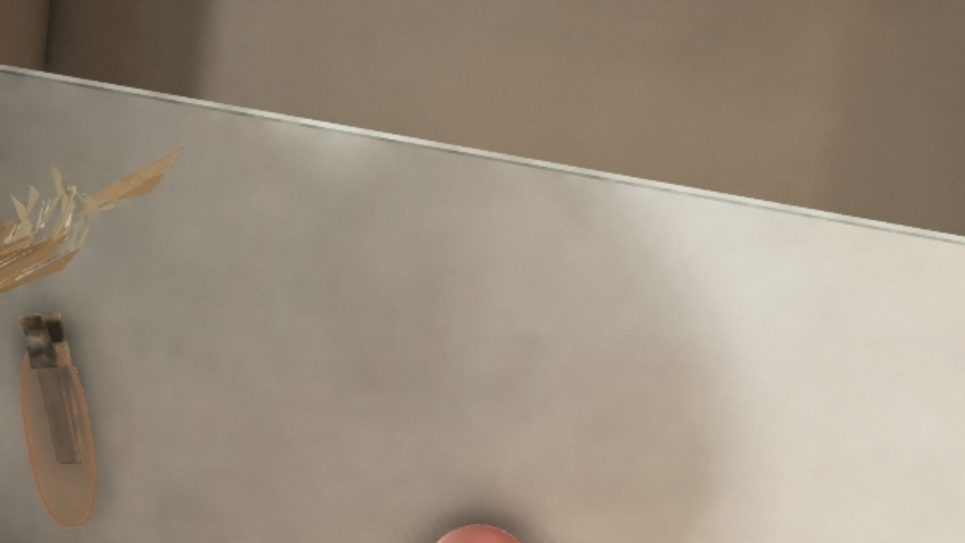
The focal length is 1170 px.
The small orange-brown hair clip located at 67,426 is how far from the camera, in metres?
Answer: 0.303 metres
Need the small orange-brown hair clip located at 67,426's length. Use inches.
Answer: 2.3 inches
